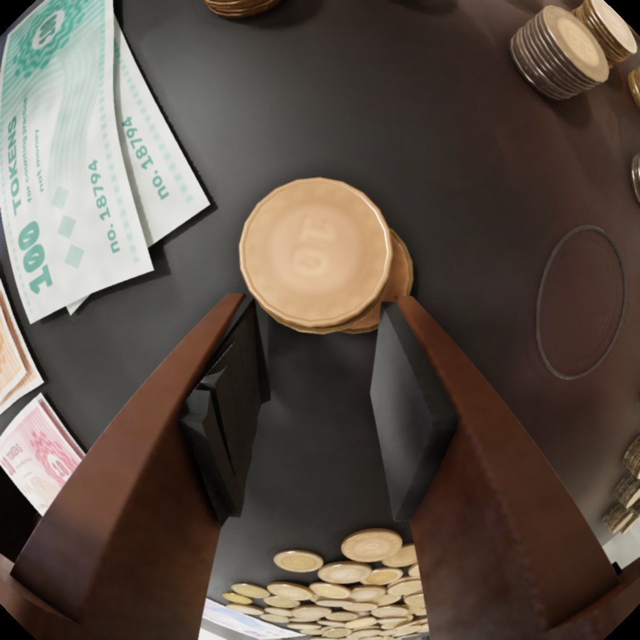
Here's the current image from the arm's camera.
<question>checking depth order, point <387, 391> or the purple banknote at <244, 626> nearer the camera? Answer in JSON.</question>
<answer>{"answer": "point <387, 391>"}</answer>
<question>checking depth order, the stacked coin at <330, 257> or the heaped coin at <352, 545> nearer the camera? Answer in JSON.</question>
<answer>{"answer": "stacked coin"}</answer>
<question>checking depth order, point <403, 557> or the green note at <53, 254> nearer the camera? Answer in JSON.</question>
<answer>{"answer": "green note at <53, 254>"}</answer>
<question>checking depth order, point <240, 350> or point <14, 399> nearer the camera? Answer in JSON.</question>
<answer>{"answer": "point <240, 350>"}</answer>
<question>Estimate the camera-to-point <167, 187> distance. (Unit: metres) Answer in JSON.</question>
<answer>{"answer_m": 0.065}</answer>
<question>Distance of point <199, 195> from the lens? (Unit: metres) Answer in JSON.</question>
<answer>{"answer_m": 0.066}</answer>
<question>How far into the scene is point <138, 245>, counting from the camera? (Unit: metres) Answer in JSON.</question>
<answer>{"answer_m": 0.067}</answer>
